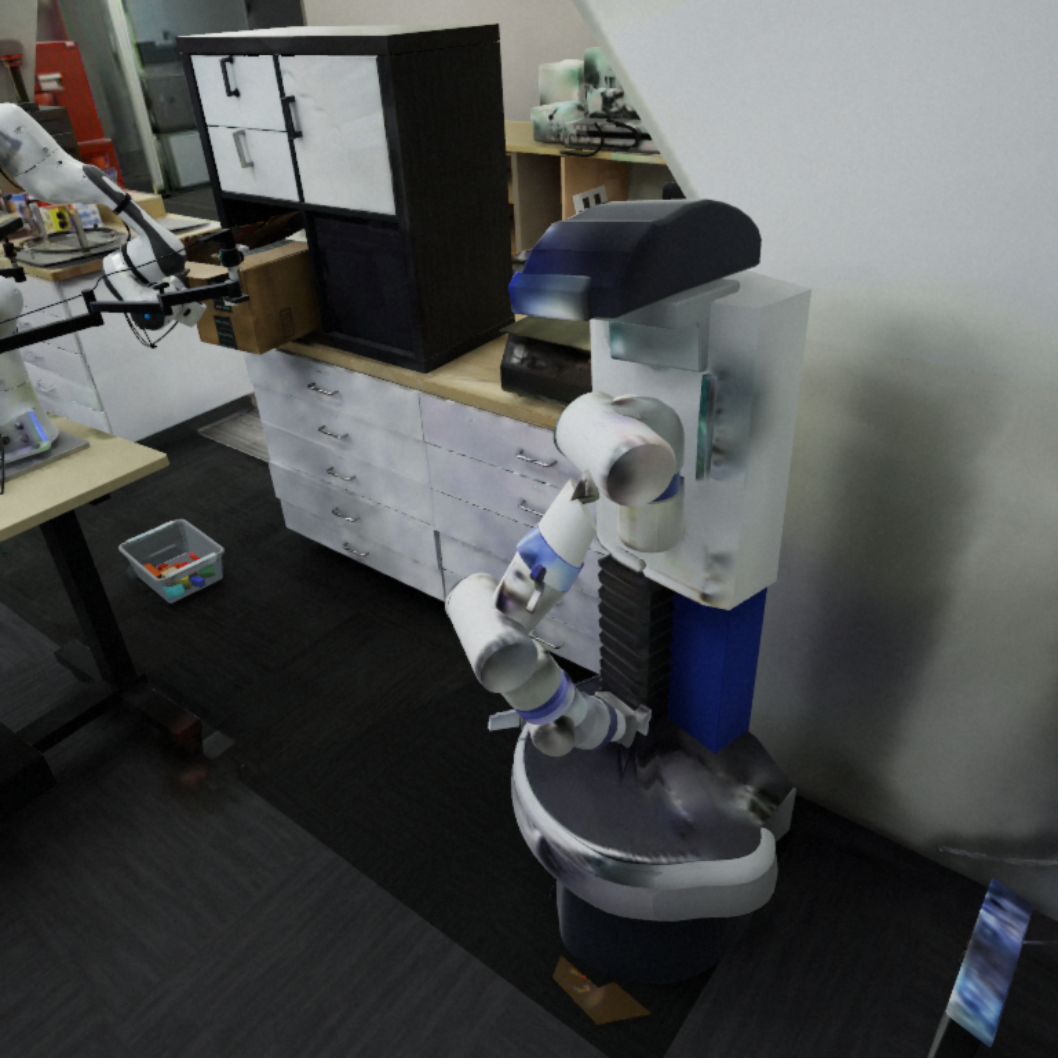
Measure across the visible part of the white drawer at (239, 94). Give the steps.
Real size ≈ 16.9 cm
Edge pixels: (239, 55), (239, 126)
Size in the image = 126 - 55 = 71 px
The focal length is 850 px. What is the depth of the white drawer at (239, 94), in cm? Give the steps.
Depth = focal length × real size / size in the image = 850 × 16.9 / 71 = 202.3 cm
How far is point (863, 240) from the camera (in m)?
1.399
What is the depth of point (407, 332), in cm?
220.8
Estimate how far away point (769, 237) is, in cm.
149.2
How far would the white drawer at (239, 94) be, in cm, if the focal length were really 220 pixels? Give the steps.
Depth = focal length × real size / size in the image = 220 × 16.9 / 71 = 52.4 cm
